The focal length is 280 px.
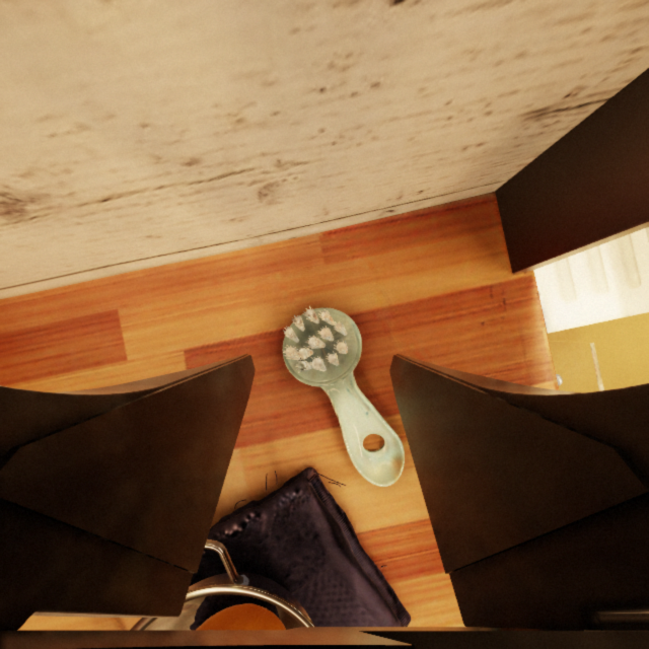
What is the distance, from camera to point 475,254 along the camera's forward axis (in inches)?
6.02

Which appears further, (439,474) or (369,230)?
(369,230)

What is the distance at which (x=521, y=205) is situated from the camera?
137 millimetres

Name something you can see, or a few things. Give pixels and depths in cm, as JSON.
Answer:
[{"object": "scrub brush", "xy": [325, 344], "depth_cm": 13.6}]

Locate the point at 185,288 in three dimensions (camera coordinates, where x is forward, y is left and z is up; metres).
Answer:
(0.152, 0.077, 0.020)

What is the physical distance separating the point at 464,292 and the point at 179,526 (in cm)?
15.6

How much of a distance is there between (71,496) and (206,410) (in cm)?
4.0

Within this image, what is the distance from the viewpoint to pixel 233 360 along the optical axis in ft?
0.328

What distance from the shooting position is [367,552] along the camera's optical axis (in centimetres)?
15.0

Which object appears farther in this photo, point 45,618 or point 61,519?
point 45,618

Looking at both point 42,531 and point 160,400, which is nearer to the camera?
point 42,531

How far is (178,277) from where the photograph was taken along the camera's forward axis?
15.2 centimetres

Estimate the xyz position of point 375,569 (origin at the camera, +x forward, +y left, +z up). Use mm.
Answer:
(147, -27, -130)

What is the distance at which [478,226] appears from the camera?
153 mm

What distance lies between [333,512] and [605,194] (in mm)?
181

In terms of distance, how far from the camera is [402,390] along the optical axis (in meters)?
0.107

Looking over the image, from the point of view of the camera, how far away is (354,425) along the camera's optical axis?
146mm

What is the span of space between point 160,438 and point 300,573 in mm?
127
